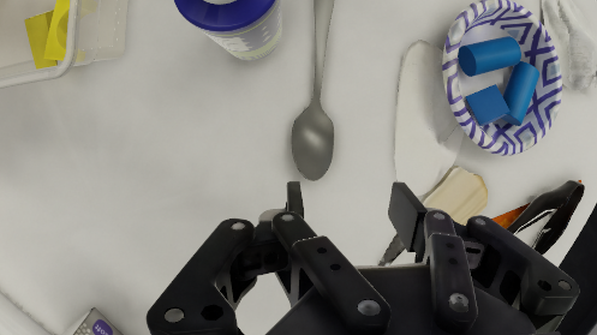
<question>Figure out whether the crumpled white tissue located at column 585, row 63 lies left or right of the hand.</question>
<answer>right</answer>
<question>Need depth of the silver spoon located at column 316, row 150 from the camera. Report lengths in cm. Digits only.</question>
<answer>27.4</answer>
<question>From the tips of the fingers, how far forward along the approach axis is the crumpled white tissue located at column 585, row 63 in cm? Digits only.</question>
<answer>10.8</answer>
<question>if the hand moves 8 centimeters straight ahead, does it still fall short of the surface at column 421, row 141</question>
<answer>yes</answer>
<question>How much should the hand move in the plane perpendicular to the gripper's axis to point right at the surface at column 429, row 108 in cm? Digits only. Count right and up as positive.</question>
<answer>[+10.2, +3.0]</answer>
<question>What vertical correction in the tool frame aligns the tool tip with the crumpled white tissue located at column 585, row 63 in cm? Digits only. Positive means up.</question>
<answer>+11.0</answer>
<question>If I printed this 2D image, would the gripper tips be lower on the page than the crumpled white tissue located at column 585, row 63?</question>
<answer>yes</answer>
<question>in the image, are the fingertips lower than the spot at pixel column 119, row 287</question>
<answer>no</answer>
